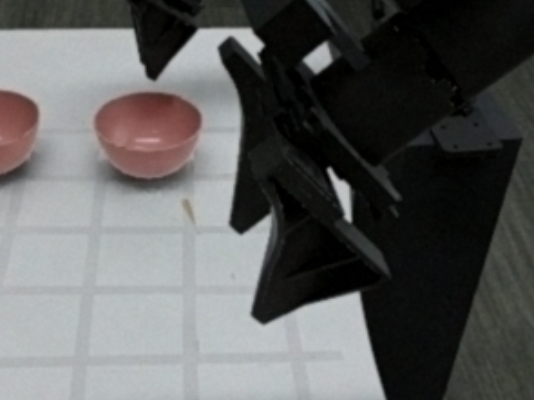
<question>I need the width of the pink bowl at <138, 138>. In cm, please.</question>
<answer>roughly 10.8 cm</answer>
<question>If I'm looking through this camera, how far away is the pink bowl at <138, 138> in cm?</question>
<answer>roughly 98.6 cm</answer>
